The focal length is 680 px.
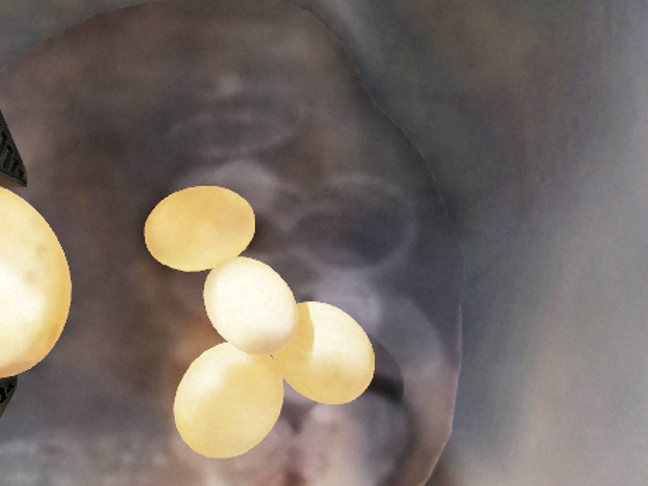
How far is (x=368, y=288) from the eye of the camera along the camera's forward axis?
33.0 cm

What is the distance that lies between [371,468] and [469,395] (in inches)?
2.32

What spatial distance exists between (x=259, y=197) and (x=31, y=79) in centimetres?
13.1

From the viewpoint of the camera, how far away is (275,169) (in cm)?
33.2

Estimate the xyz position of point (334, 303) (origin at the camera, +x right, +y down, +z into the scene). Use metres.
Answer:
(0.005, 0.029, 0.329)

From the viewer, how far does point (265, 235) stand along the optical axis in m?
0.332

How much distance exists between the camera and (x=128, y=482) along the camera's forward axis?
1.060ft

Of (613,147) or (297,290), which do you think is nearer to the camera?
(613,147)

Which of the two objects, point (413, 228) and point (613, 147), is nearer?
point (613, 147)

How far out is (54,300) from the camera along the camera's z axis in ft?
0.576

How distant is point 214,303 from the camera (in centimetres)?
29.8

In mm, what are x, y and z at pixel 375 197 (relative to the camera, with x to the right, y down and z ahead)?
(25, -22, 341)

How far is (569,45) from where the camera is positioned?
22.5 centimetres

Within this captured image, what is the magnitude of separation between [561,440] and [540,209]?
8.6 centimetres

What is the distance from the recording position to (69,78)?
33.7 cm

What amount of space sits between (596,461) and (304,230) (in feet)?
0.564

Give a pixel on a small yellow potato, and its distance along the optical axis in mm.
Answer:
(226, 386), 294 mm
